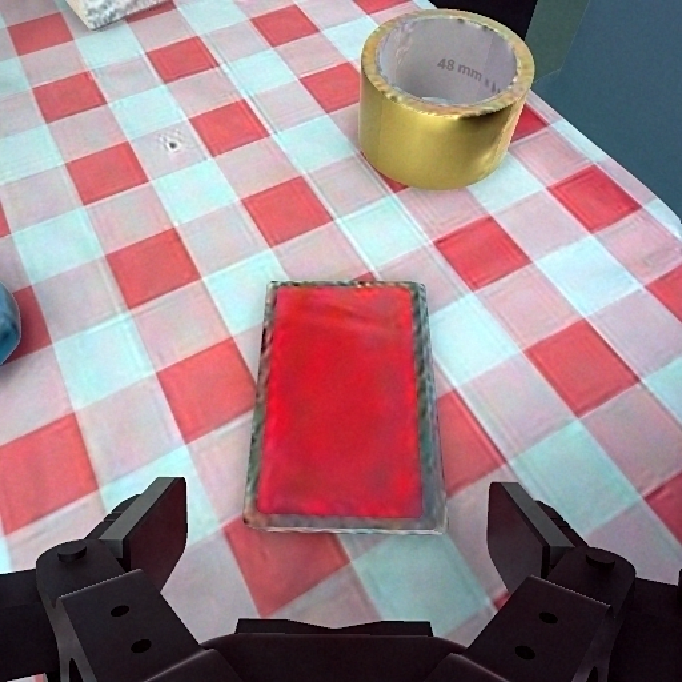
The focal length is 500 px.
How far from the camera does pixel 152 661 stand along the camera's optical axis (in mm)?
62

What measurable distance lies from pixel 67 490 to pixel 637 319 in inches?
11.14

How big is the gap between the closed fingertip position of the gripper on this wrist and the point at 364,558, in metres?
0.069

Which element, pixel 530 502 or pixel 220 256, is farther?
pixel 220 256

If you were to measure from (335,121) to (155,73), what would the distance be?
5.26 inches

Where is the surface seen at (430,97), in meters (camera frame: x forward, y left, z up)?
(0.333, -0.060, 0.163)

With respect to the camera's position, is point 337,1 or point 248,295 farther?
point 337,1

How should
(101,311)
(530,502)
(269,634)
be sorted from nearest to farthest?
(269,634)
(530,502)
(101,311)

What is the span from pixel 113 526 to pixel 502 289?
0.216 metres

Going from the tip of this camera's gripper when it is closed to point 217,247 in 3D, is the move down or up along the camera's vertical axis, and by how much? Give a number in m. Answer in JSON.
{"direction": "up", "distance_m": 0.099}

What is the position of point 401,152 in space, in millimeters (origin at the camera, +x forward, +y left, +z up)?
(277, -34, 105)

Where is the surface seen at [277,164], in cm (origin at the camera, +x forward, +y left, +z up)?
(30.4, 3.9, 10.8)

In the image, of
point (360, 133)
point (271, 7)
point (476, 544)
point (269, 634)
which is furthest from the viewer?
point (271, 7)

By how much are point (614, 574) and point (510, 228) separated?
0.223 metres

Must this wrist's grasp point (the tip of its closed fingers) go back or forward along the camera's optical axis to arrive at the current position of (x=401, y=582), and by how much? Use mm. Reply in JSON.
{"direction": "forward", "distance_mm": 51}

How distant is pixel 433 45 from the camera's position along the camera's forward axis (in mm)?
302

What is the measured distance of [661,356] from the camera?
244mm

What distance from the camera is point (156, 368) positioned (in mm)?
240

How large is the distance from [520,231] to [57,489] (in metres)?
0.265

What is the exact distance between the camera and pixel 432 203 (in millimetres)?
290

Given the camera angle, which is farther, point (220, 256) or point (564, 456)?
point (220, 256)

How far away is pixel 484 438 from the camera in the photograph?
0.737 ft

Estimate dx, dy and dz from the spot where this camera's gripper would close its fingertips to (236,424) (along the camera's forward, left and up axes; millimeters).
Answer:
(81, 47, 9)

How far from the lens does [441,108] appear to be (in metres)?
0.251

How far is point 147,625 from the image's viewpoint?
0.225 ft

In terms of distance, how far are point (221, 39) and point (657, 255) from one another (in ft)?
1.068

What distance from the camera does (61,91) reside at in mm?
335
